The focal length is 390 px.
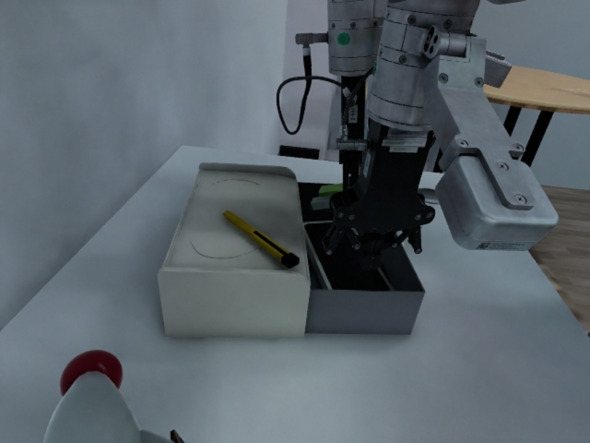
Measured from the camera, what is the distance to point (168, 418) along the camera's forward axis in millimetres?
311

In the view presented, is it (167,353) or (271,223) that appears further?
(271,223)

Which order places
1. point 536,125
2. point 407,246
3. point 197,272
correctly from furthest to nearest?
point 536,125, point 407,246, point 197,272

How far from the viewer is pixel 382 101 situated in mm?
272

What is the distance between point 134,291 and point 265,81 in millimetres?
1553

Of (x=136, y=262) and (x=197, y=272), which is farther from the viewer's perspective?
(x=136, y=262)

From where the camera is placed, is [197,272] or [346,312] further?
[346,312]

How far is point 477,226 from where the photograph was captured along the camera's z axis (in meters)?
0.170

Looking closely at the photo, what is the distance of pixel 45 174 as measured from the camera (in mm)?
411

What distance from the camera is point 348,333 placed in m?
0.396

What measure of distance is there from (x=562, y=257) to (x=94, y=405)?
229.1cm

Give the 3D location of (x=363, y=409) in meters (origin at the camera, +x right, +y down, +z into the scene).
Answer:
(0.059, 0.161, 0.331)

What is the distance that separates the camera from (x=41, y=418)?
0.303 m

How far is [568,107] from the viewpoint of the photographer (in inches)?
54.12

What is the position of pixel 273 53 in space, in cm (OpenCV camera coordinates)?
(-10.8, -83.8, 192.6)

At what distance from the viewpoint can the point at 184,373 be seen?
34.7cm

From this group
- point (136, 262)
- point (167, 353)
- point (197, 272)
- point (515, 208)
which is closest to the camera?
point (515, 208)

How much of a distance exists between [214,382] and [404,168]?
245 millimetres

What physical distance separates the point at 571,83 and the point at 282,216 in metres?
1.987

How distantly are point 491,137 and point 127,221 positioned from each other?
48.9 centimetres

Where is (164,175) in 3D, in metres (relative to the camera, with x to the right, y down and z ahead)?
(-0.228, -0.080, 0.676)

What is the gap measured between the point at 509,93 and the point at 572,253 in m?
0.983

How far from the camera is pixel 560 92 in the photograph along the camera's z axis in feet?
5.234
